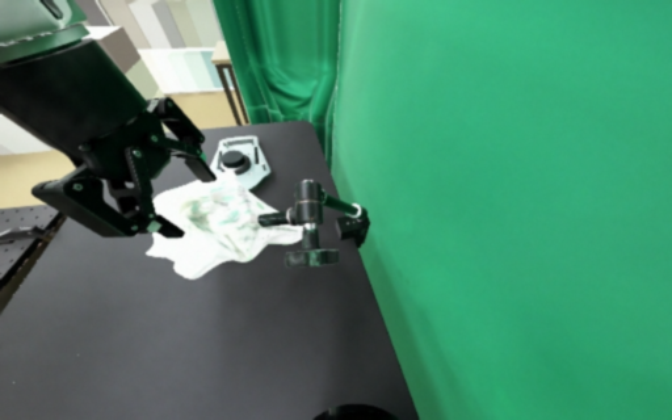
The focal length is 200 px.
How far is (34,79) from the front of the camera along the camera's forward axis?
0.117 meters

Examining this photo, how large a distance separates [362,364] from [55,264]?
0.673 m

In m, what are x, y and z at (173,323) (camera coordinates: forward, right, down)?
(0.366, -0.302, 0.212)

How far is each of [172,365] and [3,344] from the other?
11.76 inches

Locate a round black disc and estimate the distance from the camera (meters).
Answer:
(230, 160), 0.566 meters

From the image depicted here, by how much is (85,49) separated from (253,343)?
41.1cm

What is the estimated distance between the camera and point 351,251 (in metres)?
0.471

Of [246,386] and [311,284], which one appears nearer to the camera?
[246,386]

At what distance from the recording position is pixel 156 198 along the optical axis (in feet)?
0.926

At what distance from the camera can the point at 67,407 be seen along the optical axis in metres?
0.294

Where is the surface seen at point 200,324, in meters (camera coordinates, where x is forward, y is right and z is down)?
(0.366, -0.253, 0.214)

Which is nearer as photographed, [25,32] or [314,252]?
[25,32]

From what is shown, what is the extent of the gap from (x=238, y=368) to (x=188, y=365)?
0.274 feet

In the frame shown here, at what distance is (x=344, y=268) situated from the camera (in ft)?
1.456

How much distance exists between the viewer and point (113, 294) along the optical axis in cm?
39.2

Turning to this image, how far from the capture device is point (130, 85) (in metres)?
0.161

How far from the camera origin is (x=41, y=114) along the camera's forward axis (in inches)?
4.98
